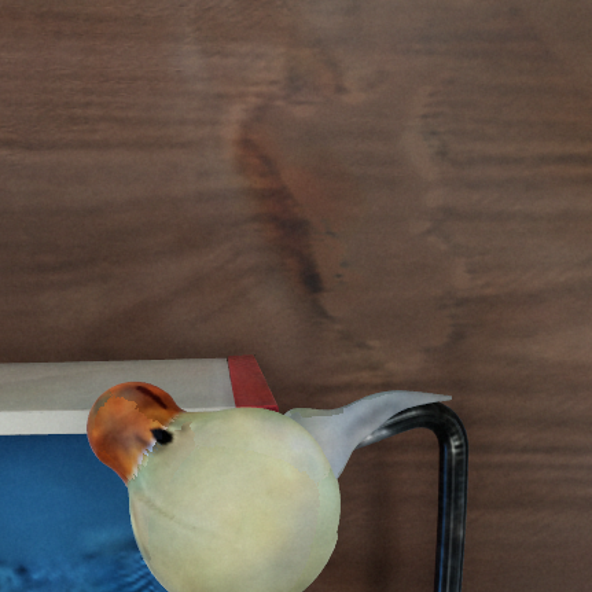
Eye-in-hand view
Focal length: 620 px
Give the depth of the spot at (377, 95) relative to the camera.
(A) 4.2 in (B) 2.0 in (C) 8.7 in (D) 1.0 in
C
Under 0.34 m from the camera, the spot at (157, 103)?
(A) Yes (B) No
A
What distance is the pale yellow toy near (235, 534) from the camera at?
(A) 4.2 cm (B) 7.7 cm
B
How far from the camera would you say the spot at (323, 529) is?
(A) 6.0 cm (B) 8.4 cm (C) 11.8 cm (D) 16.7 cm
B
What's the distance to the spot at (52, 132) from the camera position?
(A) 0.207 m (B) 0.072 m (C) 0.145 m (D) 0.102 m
A
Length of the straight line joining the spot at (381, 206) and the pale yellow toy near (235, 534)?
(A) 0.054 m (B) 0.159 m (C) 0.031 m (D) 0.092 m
B
